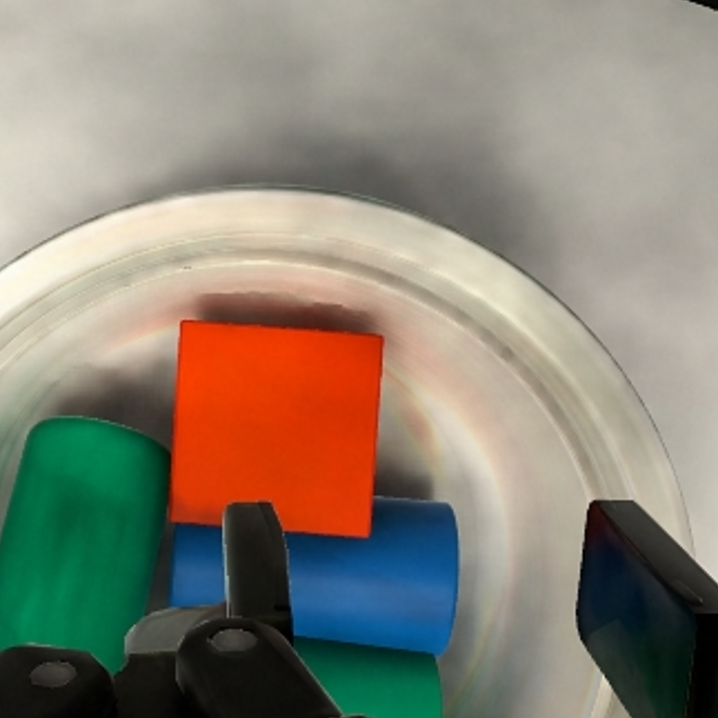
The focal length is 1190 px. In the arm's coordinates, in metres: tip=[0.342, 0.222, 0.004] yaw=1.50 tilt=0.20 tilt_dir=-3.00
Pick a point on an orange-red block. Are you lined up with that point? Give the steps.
Orange-red block: pixel (252, 403)
Spot straight below the gripper: (361, 451)
Offset right in the image ≈ -0.024 m
Offset up in the image ≈ 0.014 m
Image right, in the arm's axes = (cos(yaw), sin(yaw)) = (cos(1.50), sin(1.50)) = (0.071, 0.997)
Image up, in the arm's axes = (-sin(yaw), cos(yaw)) = (-0.997, 0.071)
Move = offset right · image right + offset up · image up = -0.024 · (0.071, 0.997) + 0.014 · (-0.997, 0.071) = (-0.016, -0.023) m
New position = tip + move = (0.342, 0.222) + (-0.016, -0.023) = (0.326, 0.199) m
Length of the move = √((-0.016)² + (-0.023)²) = 0.028 m
Lined up (within 0.02 m)? 0.028 ≥ 0.02, so no
